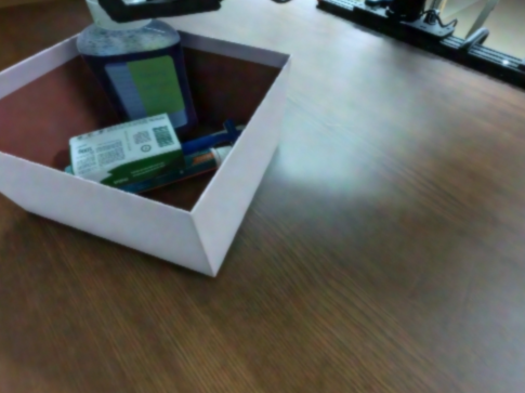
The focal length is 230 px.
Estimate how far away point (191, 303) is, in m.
0.18
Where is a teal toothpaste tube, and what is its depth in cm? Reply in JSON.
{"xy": [206, 162], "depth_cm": 23.6}
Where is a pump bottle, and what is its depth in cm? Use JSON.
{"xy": [132, 81], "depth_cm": 21.0}
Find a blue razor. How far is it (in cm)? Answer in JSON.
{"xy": [213, 139], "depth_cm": 24.5}
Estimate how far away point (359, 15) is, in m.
0.51
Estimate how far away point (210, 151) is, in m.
0.24
